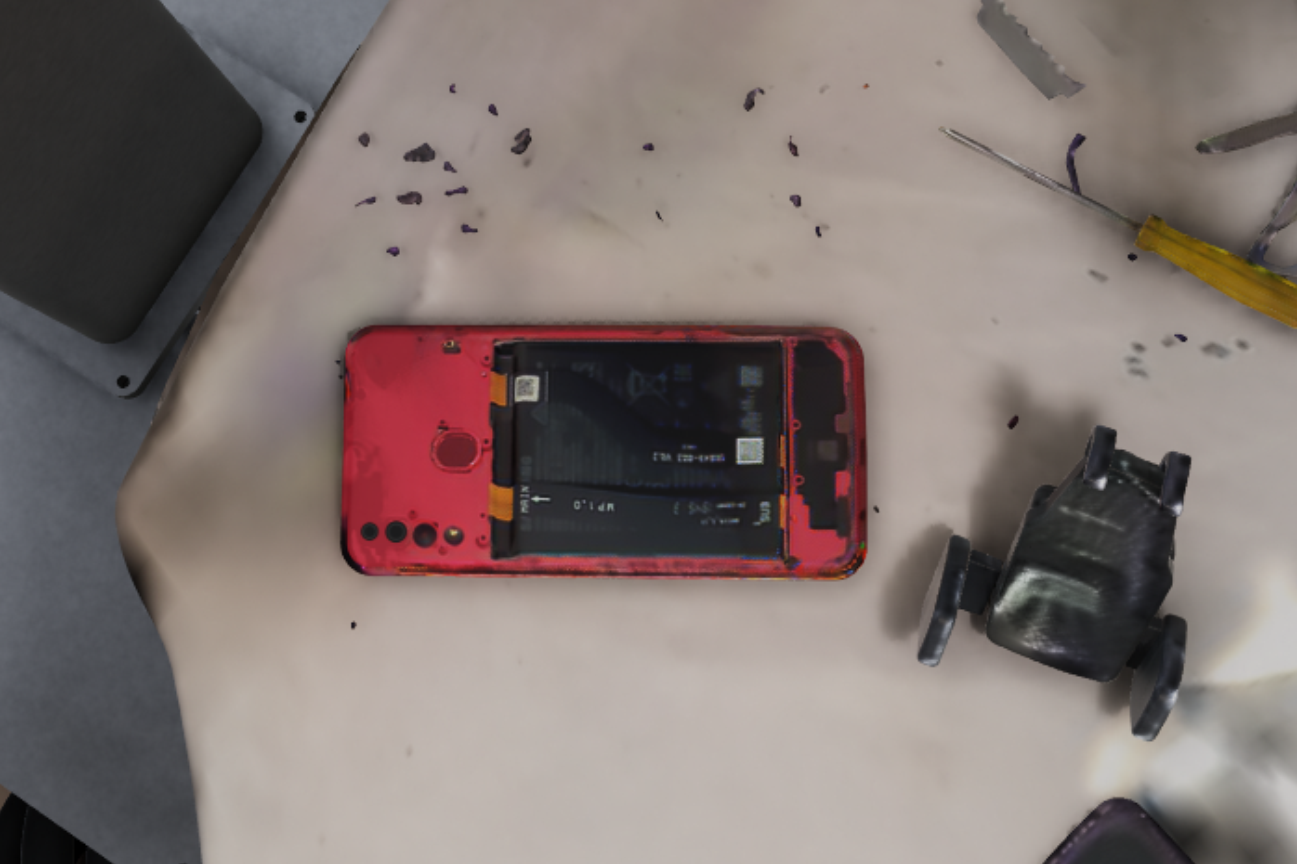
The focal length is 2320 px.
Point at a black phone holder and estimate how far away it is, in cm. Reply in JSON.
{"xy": [1065, 580], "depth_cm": 69.2}
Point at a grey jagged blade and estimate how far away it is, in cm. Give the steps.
Location: (995, 13)
Edge pixels: (982, 5), (1071, 96)
Size in the image = √((1071 − 982)² + (96 − 5)²) = 127 px
Physical size ≈ 4.1 cm
Distance from the camera = focal length × physical size ÷ size in the image = 2320 × 4.1 ÷ 127 = 74.9 cm
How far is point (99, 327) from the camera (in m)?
1.111
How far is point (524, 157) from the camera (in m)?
0.764
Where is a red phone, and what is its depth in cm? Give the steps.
Location: (627, 459)
Edge pixels: (343, 453), (867, 453)
Size in the image = 867 − 343 = 524 px
Physical size ≈ 16.7 cm
Distance from the camera = focal length × physical size ÷ size in the image = 2320 × 16.7 ÷ 524 = 73.9 cm
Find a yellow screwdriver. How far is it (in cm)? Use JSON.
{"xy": [1292, 309], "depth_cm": 72.1}
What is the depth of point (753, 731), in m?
0.726
